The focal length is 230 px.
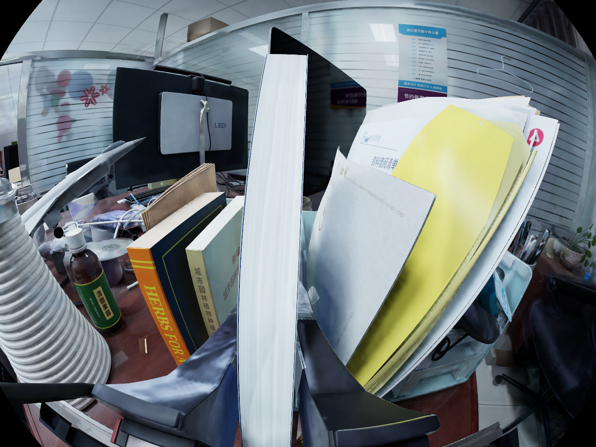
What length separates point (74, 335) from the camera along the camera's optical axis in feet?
0.532

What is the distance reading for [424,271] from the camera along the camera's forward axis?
0.110 metres

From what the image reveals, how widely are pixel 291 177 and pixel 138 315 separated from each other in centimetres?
40.8

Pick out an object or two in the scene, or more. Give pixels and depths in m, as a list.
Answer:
- thick book (272, 391): 0.058 m
- grey model airplane (35, 217): 0.202 m
- brown bottle (97, 297): 0.237 m
- flat panel (209, 111): 0.854 m

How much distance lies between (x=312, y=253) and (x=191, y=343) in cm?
15.6

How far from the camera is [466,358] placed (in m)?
0.194

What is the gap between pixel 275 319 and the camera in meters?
0.062

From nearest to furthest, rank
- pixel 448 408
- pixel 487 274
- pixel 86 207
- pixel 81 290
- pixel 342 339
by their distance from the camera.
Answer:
pixel 487 274 → pixel 342 339 → pixel 448 408 → pixel 81 290 → pixel 86 207

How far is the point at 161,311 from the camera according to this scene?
0.126 metres

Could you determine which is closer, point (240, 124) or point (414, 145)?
point (414, 145)

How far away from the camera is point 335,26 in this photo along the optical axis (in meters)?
1.113

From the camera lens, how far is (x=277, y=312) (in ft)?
0.204

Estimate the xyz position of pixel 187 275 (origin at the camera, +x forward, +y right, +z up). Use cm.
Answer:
(15.4, -8.0, -3.8)

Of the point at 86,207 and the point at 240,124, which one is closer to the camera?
the point at 86,207

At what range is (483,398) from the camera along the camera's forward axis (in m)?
0.691

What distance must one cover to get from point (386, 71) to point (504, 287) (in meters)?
1.351

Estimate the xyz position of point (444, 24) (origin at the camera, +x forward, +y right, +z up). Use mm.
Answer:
(824, 861, 1167)
